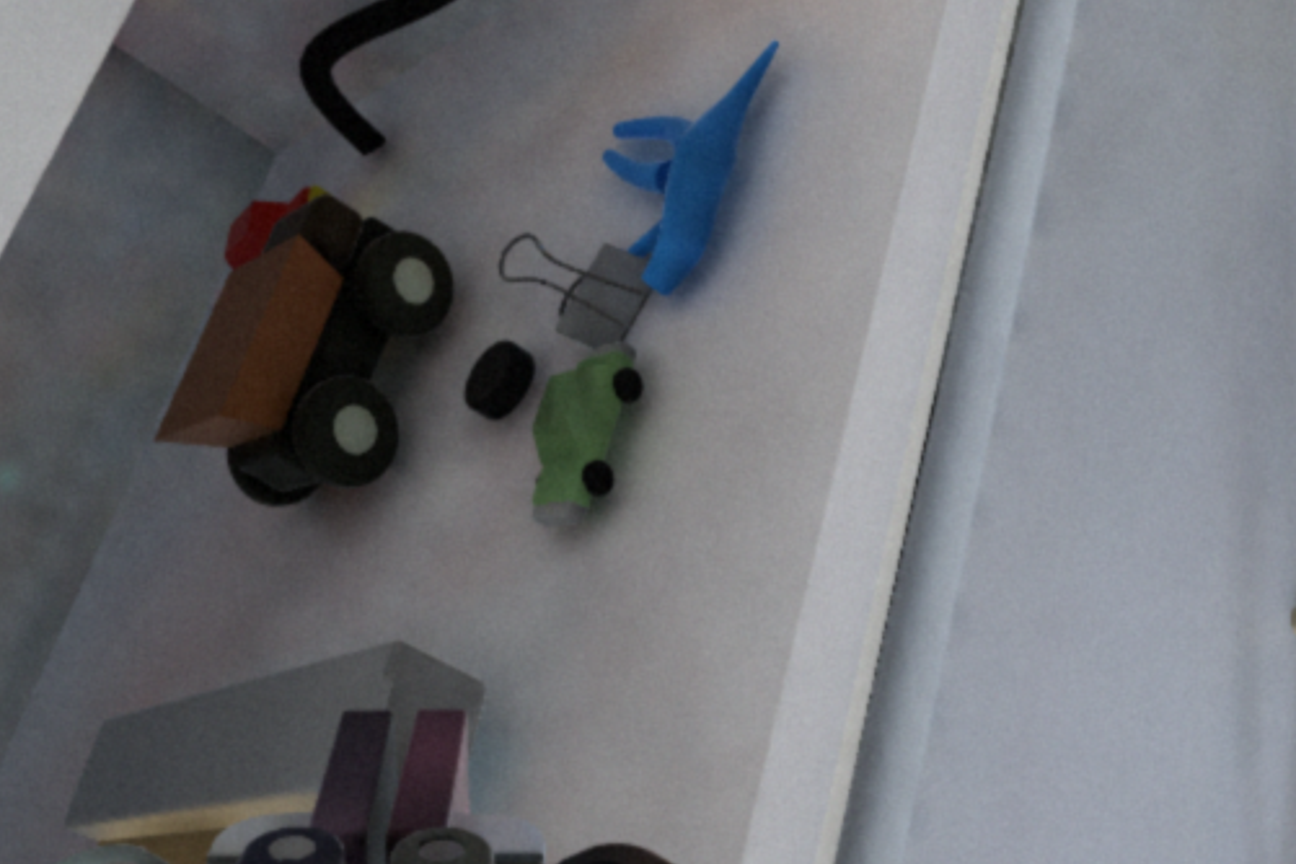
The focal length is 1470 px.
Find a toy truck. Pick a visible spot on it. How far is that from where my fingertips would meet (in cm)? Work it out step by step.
Where the fingertips would meet: pixel (406, 776), depth ≈ 21.1 cm
Toy truck: pixel (257, 353), depth ≈ 44.4 cm
Ahead = object depth − fingertip depth = 44.4 − 21.1 = 23.3 cm
Right of the fingertips ≈ -6.6 cm
Down from the fingertips ≈ -7.2 cm
Total distance = √(ahead² + right² + down²) = √(23.3² + (-6.6)² + (-7.2)²) = 25.3 cm
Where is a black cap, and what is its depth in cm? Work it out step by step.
Position in the image: (492, 389)
Opposite edges: (481, 416), (517, 345)
Span in pixels = √((517 − 481)² + (416 − 345)²) = 80 px
Real span ≈ 2.3 cm
Depth = focal length × real span ÷ span in pixels = 1470 × 2.3 ÷ 80 = 42.3 cm
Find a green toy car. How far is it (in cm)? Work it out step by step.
Position in the image: (580, 422)
Opposite edges: (550, 527), (608, 344)
Span in pixels = √((608 − 550)² + (527 − 344)²) = 192 px
Real span ≈ 5.0 cm
Depth = focal length × real span ÷ span in pixels = 1470 × 5.0 ÷ 192 = 38.3 cm
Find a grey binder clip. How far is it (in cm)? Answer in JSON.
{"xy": [622, 285], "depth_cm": 39.4}
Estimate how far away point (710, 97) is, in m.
0.421
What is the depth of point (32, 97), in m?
0.206
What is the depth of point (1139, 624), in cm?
33.9
